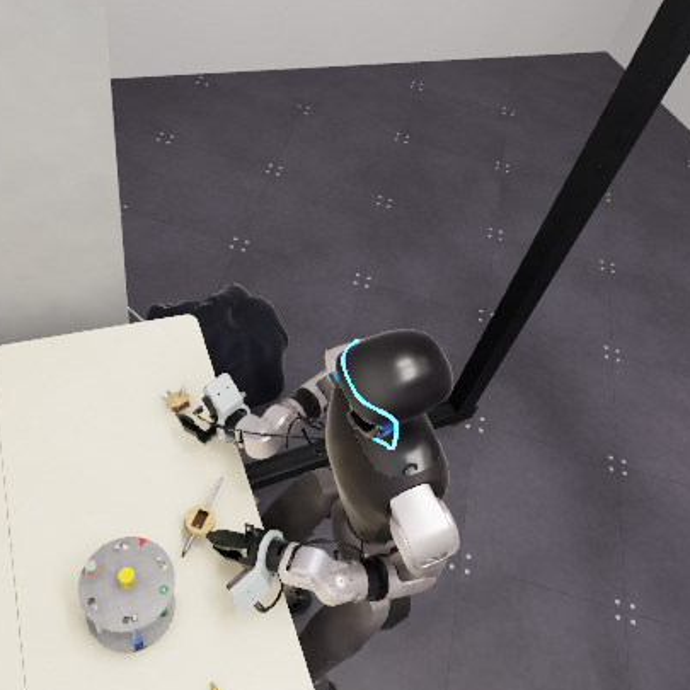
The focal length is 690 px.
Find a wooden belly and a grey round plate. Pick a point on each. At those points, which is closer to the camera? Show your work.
Wooden belly: pixel (200, 515), depth ≈ 115.8 cm
Grey round plate: pixel (121, 598), depth ≈ 96.7 cm
Comparison: 96.7 < 115.8
Closer: grey round plate
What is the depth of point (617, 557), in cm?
211.3
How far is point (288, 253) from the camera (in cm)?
270.2
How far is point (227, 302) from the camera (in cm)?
212.8
